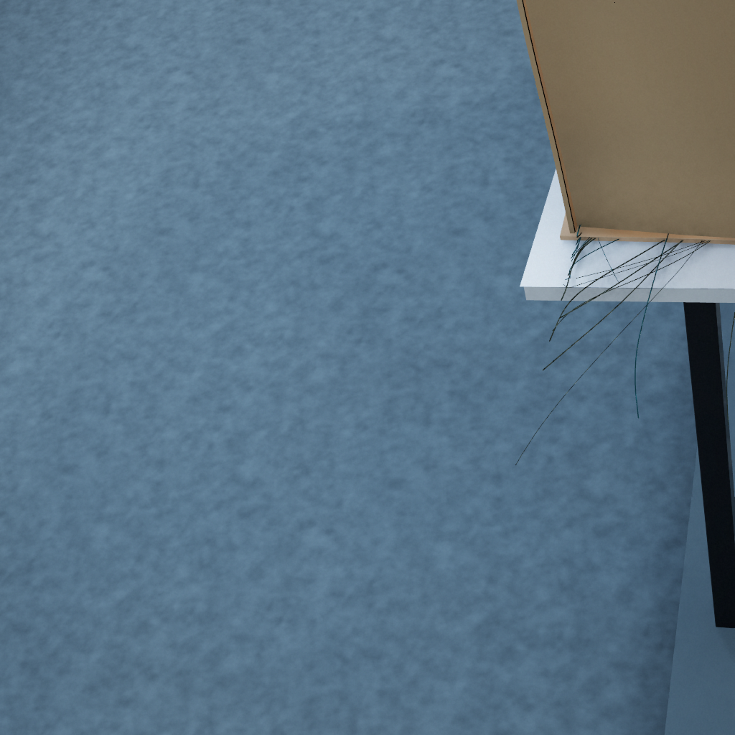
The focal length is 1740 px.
(1) How far does the surface at (192, 171) lie from the point of view of this shot, in metres? Answer in JSON.
Solution: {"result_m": 3.16}
(2) What's the camera depth reading for the surface at (466, 425), in metres? Answer in JSON.
Solution: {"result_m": 2.63}
(3) Quick one: depth of the surface at (639, 494), in metres? Answer in JSON.
Solution: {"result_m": 2.47}
(4) How much more distant from the viewpoint is the surface at (274, 670) than the surface at (715, 421), in metres? Answer in JSON.
Solution: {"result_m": 0.41}
(5) How far is the surface at (639, 494) away from the surface at (192, 171), in metres? Answer in JSON.
Solution: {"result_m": 1.12}
